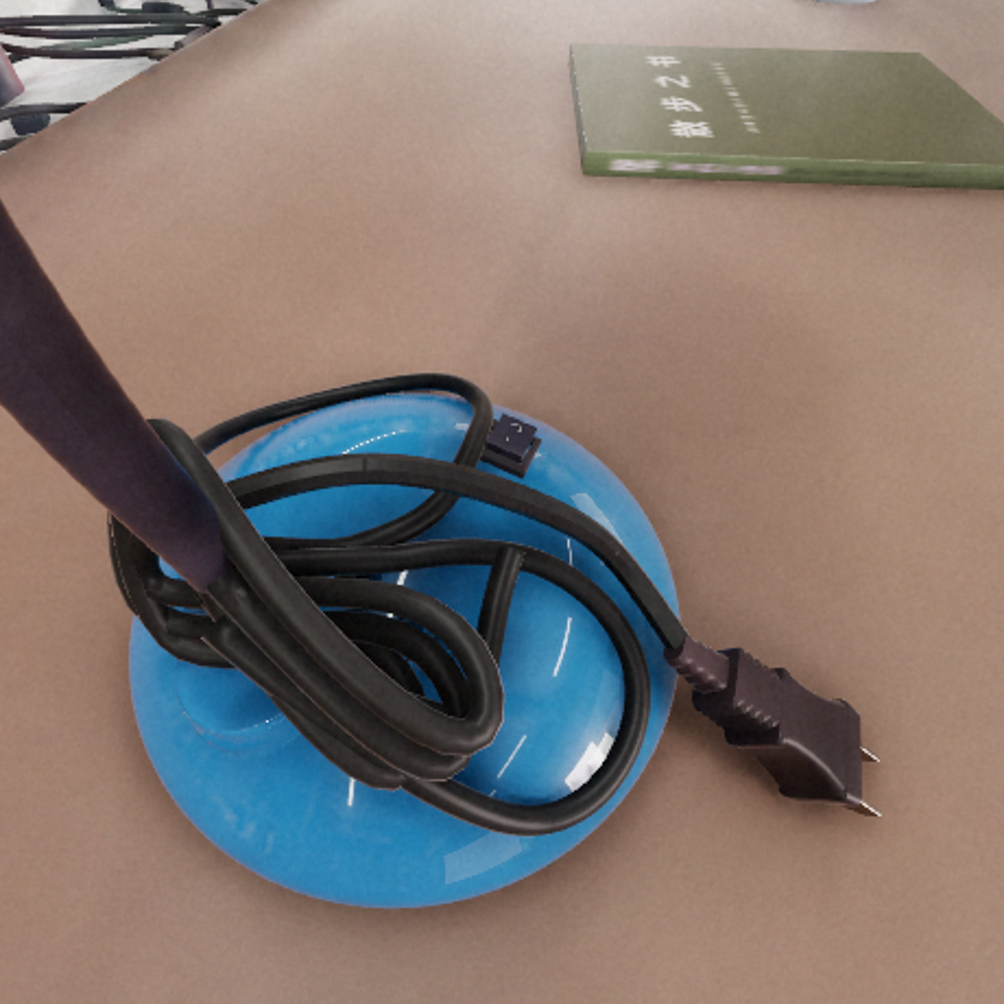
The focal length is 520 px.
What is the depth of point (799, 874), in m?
0.114
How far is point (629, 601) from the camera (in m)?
0.122
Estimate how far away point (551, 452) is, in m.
0.142
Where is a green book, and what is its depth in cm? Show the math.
Location: (804, 112)
Edges: (574, 108), (1003, 122)
Span in the image = sqrt((1003 - 574)^2 + (122 - 108)^2) = 429 px
Physical span ≈ 24.2 cm
Depth = focal length * physical span / span in the image = 520 * 24.2 / 429 = 29.3 cm
